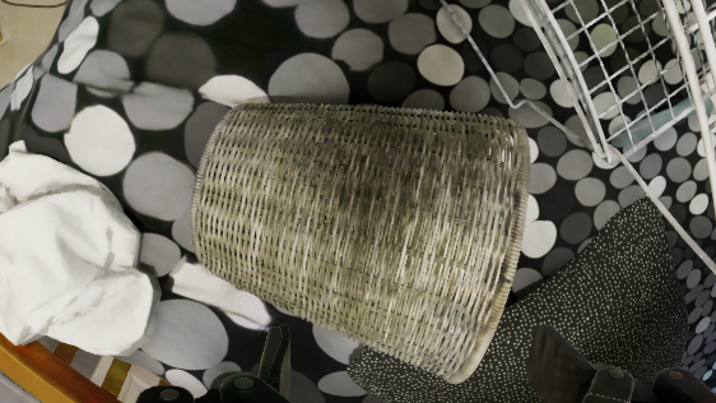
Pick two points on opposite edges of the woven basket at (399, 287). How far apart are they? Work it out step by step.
Real size ~ 21.2 cm
Opposite edges: (340, 333), (373, 106)
Size in pixels = sqrt((373 - 340)**2 + (333 - 106)**2) = 229 px
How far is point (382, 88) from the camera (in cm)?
50.2
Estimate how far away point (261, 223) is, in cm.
38.6
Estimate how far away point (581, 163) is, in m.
0.56
